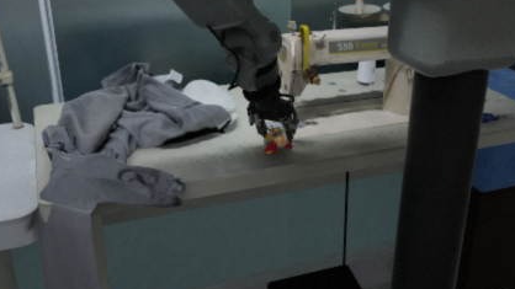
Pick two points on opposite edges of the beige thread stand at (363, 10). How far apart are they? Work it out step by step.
Physical size ≈ 12.1 cm
Edges: (338, 10), (380, 10)
Size in the image = 380 - 338 = 42 px
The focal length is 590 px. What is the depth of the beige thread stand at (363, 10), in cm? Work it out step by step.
Distance = focal length × physical size / size in the image = 590 × 12.1 / 42 = 170.0 cm
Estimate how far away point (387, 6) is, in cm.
177.9
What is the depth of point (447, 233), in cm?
112.2
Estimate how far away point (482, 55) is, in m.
0.980
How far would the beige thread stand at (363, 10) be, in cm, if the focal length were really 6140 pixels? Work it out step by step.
Distance = focal length × physical size / size in the image = 6140 × 12.1 / 42 = 1768.9 cm
